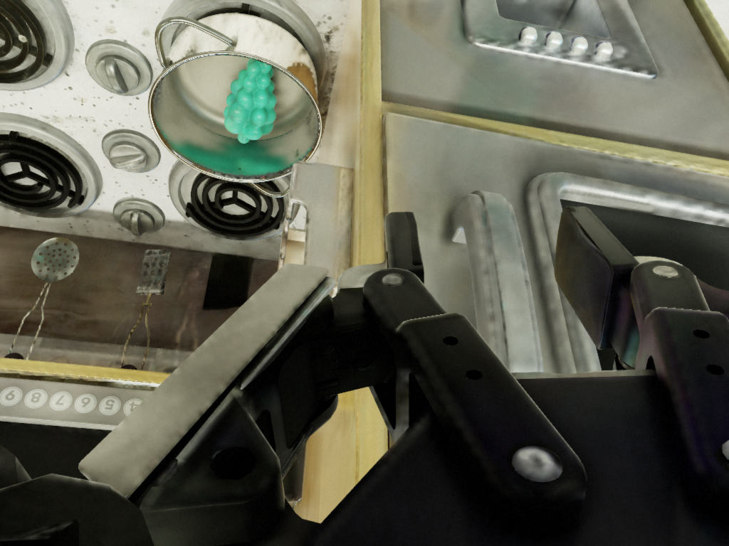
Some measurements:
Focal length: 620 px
1. what is distance of point (x=139, y=26) to the camera
Report lengths in inches.
Around 19.4 inches.
2. What's the distance to the hanging utensil at pixel (x=40, y=249) from the camera position (inches)?
Around 24.1 inches.
3. Note to self: check how much farther the hanging spatula at pixel (x=151, y=282) is from the camera than point (x=499, y=41). Report lengths in inches.
Around 8.5 inches.
